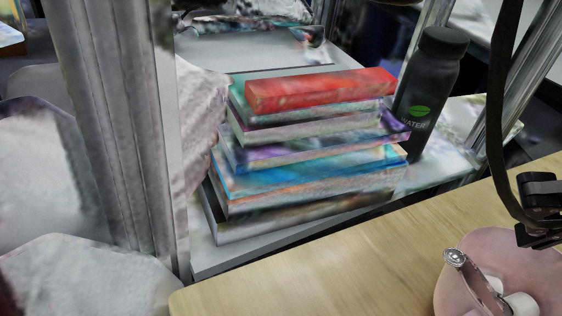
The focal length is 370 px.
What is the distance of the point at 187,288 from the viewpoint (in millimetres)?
380

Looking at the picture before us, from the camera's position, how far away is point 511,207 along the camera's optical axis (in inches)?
6.02

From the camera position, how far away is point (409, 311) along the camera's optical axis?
15.25 inches

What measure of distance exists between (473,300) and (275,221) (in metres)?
0.257

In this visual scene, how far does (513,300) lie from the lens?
1.220 feet

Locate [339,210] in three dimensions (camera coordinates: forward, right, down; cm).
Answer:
(54.7, 8.7, 7.9)

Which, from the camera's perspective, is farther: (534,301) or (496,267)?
(496,267)

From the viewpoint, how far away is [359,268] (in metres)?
0.421

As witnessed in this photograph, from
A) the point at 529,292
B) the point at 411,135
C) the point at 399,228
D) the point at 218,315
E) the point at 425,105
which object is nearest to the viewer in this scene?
the point at 218,315

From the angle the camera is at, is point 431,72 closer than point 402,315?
No

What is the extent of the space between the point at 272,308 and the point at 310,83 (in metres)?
0.281

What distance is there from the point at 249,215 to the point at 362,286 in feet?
0.520

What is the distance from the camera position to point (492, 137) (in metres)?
0.126

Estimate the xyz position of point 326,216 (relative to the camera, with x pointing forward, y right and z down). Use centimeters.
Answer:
(54.3, 6.7, 8.7)

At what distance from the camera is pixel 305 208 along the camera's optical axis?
507 millimetres

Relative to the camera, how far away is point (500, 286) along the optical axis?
1.264 feet

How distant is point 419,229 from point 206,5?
0.872m

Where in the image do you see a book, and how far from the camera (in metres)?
(350,85), 0.494 metres
